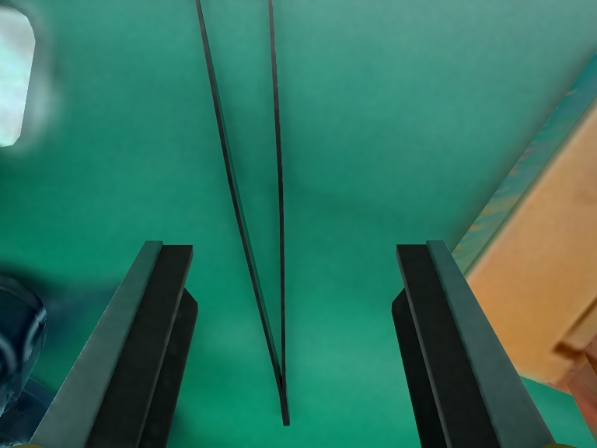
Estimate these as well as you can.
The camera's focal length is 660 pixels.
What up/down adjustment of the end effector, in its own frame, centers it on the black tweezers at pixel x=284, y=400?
down 9.6 centimetres
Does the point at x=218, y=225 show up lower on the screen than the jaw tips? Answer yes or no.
no
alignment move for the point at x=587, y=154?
right 8.9 centimetres; up 1.7 centimetres
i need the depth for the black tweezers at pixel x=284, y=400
26.6 centimetres
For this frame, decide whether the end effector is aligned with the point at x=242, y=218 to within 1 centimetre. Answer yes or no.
no
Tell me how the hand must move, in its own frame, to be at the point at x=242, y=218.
left 1.8 centimetres; down 1.2 centimetres; forward 5.6 centimetres
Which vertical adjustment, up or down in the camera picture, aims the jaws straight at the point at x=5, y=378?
down
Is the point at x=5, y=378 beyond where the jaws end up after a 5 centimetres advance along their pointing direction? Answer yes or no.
no
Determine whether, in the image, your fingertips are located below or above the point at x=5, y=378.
above
